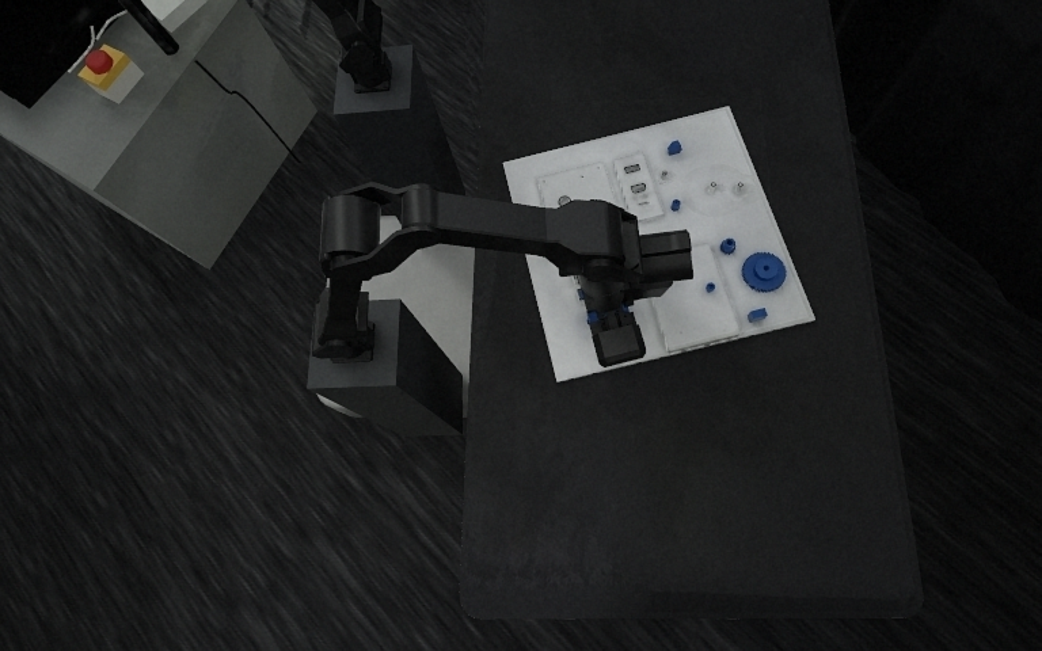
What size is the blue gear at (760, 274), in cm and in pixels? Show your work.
Physical span ≈ 6.4 cm
Endpoints: (748, 287), (778, 257)
Span in pixels = sqrt((778 - 748)^2 + (287 - 257)^2) = 42 px
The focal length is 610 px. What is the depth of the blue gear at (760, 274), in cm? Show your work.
Depth = focal length * physical span / span in pixels = 610 * 6.4 / 42 = 93.0 cm
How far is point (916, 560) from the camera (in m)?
0.782
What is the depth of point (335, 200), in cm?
59.6
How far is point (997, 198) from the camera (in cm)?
146.7
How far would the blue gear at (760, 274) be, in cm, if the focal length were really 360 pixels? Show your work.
Depth = focal length * physical span / span in pixels = 360 * 6.4 / 42 = 54.9 cm
